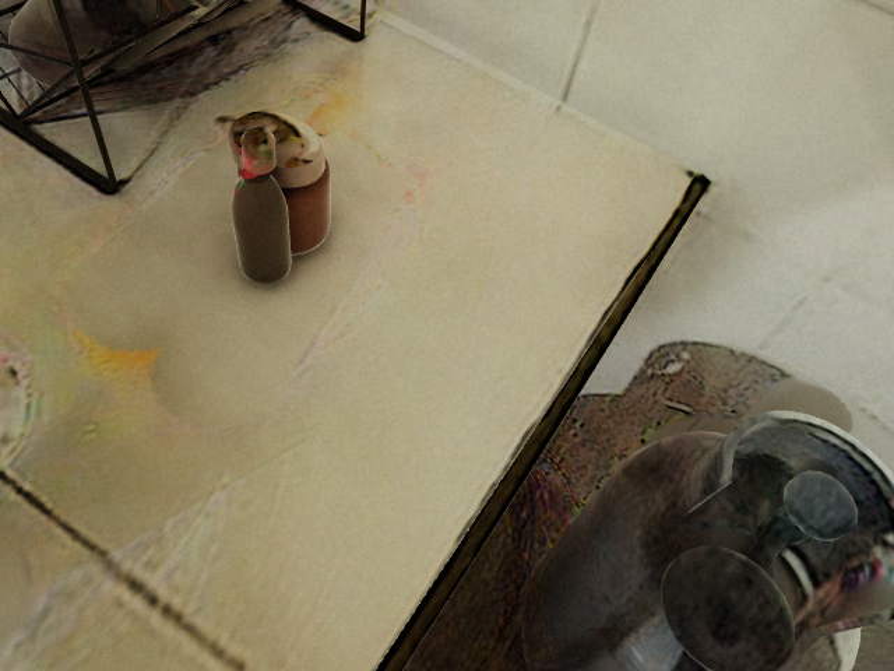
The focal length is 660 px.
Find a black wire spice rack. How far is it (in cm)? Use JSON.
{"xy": [27, 132], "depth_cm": 56.6}
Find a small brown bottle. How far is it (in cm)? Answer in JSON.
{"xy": [252, 211], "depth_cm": 45.4}
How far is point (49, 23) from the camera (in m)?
0.50
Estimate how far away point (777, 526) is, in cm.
64.7
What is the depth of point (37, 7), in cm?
50.7
